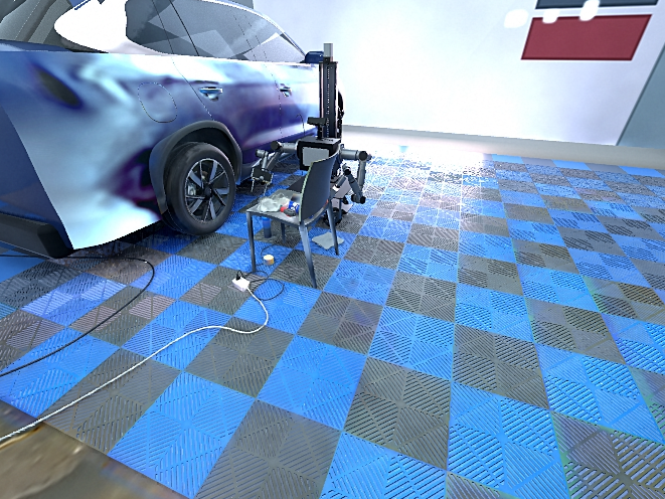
Work out how far the dark chair located at column 311, row 203 is from the camera's viewpoint. I need it in centimetres.
Answer:
182
Which one's further back, the blue car located at column 110, row 195 or the spot at pixel column 38, row 474?
Answer:
blue car located at column 110, row 195
distance camera the white power strip located at column 236, row 283
I need it in centimetres.
Answer:
200
